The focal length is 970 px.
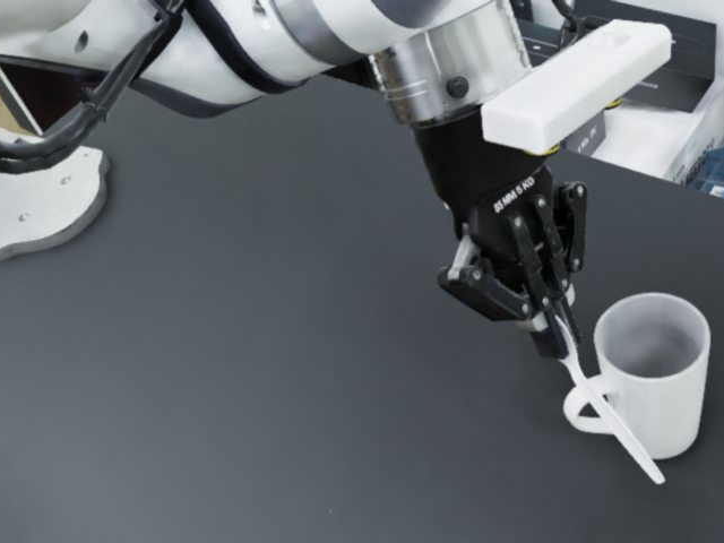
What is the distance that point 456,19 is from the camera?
0.530 metres

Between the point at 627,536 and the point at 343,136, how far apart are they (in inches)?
23.97

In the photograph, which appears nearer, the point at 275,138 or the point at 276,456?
the point at 276,456

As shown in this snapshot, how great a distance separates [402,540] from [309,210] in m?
0.429

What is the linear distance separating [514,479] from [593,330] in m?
0.170

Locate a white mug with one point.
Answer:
(640,356)

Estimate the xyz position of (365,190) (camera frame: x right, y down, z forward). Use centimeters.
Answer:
(0.5, -9.3, 111.5)

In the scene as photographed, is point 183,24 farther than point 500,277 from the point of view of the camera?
No

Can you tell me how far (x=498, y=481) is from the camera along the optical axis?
2.732 feet

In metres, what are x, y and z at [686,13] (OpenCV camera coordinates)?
(0.459, -0.366, 1.368)

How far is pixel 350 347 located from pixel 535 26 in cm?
71.1

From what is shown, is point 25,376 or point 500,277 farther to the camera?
point 25,376

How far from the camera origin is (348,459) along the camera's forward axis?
0.885 metres

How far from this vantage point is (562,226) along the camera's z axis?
0.638 m

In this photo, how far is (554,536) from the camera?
787 millimetres

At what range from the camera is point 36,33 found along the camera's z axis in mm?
318

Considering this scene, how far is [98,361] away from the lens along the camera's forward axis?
1043mm

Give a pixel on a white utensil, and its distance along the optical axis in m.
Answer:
[638, 455], 0.618 m

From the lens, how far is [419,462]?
0.865m
